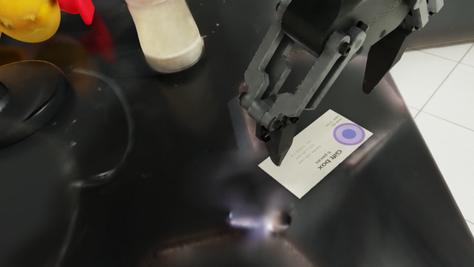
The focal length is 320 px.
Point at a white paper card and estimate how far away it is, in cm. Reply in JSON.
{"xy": [329, 146], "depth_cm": 27.4}
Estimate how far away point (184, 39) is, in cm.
34.8
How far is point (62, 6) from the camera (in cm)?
43.9
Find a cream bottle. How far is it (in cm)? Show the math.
Pixel: (163, 47)
Endpoints: (157, 3), (179, 68)
Span in the image = √((179 − 157)² + (68 − 3)²) = 69 px
Actual span ≈ 6.9 cm
Distance from the camera = focal length × actual span ÷ span in the image = 320 × 6.9 ÷ 69 = 32.0 cm
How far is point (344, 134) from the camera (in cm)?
28.0
